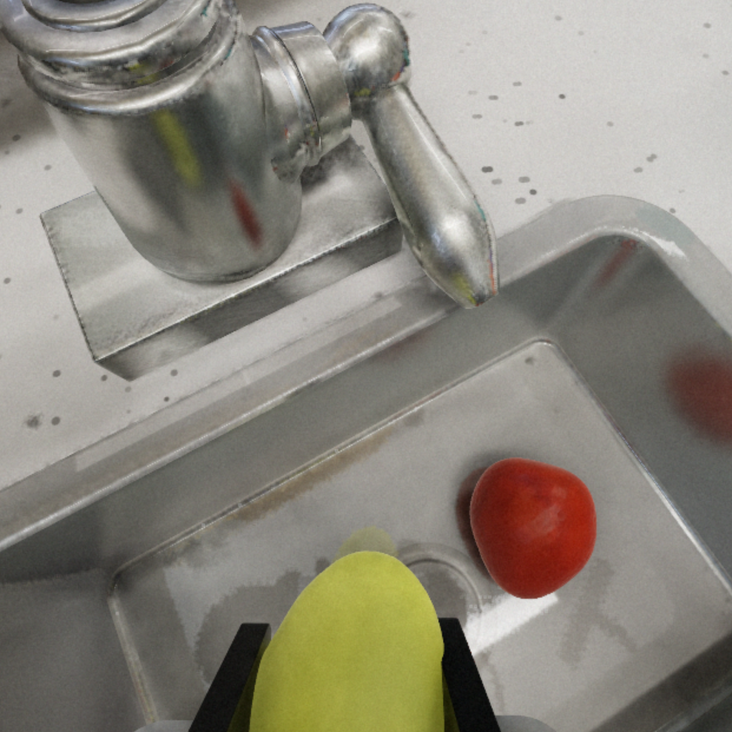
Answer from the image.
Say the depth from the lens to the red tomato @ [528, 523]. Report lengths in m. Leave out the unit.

0.141

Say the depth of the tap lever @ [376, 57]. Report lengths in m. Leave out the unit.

0.097

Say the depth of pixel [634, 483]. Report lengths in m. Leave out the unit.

0.180

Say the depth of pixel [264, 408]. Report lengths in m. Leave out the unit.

0.123

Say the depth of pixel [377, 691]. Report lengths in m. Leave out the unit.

0.078

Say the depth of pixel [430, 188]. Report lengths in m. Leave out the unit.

0.101

